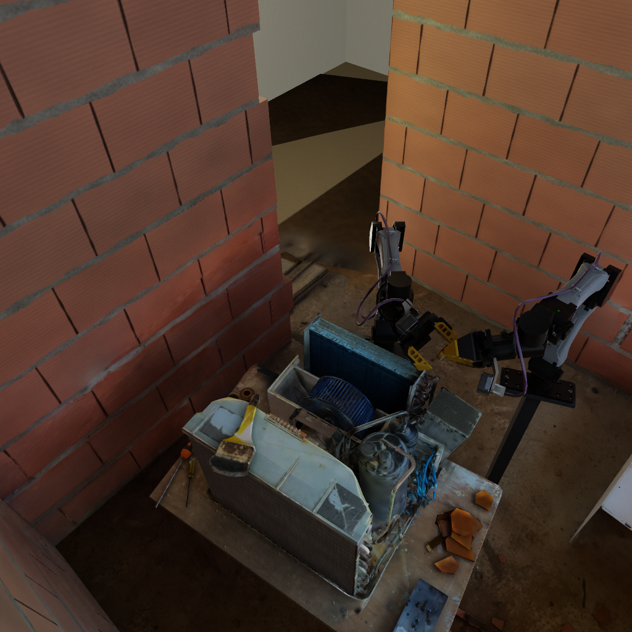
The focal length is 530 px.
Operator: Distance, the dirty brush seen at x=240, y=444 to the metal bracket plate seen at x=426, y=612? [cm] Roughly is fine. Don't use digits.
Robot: Fifty-five centimetres
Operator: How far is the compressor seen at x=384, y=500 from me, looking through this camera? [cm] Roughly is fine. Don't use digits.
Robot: One hundred twenty centimetres
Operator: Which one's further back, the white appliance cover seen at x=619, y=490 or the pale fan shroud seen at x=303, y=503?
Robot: The white appliance cover
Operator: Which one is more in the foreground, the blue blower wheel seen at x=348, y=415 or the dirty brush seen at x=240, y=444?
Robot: The dirty brush
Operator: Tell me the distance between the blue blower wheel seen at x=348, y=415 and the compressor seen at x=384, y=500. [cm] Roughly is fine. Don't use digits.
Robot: Twenty-one centimetres
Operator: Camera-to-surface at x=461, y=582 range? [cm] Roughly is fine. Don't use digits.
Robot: One hundred twenty-two centimetres
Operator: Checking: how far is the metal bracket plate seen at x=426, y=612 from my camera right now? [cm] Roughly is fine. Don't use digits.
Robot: One hundred fifteen centimetres
